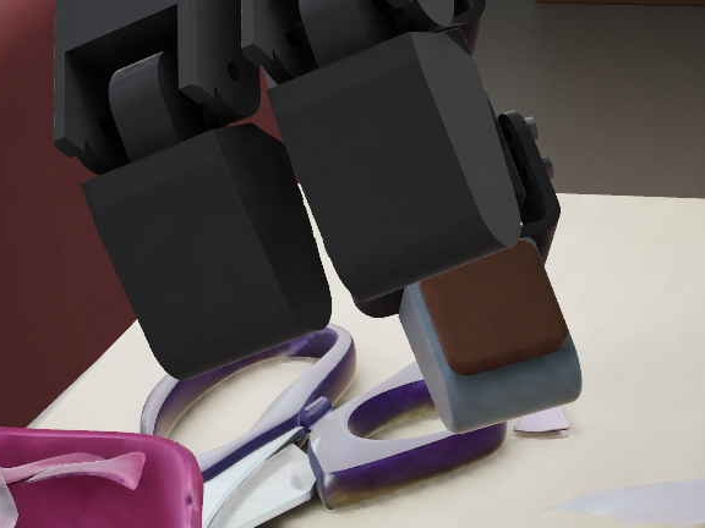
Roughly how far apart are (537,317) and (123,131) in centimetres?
13.1

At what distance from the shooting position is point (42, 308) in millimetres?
1600

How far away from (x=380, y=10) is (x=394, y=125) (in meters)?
0.015

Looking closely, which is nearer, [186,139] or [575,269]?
[186,139]

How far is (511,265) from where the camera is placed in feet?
1.858

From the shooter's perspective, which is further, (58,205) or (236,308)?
(58,205)

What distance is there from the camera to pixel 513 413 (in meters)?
0.566

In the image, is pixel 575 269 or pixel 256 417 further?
pixel 575 269

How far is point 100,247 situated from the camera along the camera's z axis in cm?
165.8

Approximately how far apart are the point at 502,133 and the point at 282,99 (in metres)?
0.150

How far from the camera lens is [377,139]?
16.85 inches

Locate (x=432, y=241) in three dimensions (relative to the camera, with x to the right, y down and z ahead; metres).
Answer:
(0.009, -0.003, 0.428)

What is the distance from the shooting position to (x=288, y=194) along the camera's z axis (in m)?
0.448

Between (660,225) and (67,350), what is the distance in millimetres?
681

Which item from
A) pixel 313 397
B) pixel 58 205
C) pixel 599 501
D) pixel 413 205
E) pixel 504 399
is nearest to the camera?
pixel 413 205

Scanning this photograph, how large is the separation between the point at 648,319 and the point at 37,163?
2.285ft

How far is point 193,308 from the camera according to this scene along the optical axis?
17.49 inches

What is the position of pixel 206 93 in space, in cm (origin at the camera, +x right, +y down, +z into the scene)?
(-1.7, -2.0, 43.8)

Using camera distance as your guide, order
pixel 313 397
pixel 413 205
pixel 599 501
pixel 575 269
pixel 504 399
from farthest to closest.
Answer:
1. pixel 575 269
2. pixel 313 397
3. pixel 599 501
4. pixel 504 399
5. pixel 413 205

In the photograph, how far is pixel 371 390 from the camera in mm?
871

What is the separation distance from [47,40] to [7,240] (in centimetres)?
8.9

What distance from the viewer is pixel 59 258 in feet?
5.297

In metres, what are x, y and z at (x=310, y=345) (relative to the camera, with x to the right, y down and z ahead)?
(-0.010, 0.020, 0.911)
